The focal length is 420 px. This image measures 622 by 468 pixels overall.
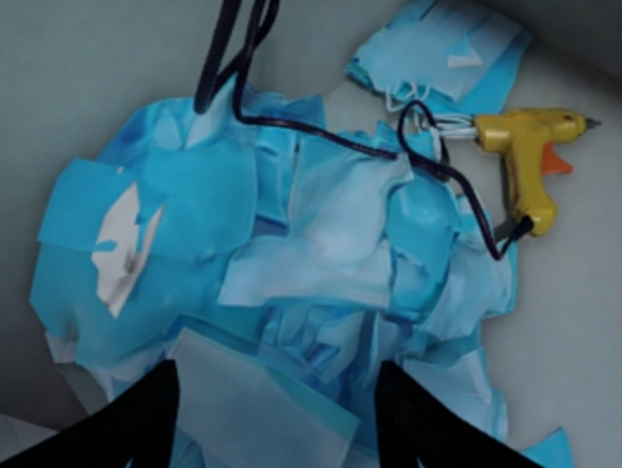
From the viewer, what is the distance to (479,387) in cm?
18.8

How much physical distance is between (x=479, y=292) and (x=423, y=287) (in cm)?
3.7

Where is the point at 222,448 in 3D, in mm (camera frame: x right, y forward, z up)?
(-31, 141, -80)

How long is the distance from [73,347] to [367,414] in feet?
0.539

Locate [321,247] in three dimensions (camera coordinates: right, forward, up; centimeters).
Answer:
(0.5, 17.7, -0.6)

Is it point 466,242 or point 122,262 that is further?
point 466,242

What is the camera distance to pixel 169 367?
0.327 ft

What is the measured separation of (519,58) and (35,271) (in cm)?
44.3

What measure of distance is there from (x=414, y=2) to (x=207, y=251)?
35.7 cm

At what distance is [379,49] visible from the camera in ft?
1.122

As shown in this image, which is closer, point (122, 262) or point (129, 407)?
point (129, 407)

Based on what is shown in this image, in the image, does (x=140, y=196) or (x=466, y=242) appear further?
(x=466, y=242)

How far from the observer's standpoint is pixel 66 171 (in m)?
0.194

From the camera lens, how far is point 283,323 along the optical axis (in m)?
0.173

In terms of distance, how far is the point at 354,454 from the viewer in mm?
178

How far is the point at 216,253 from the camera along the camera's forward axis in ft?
0.542

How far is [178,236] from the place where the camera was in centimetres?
16.3
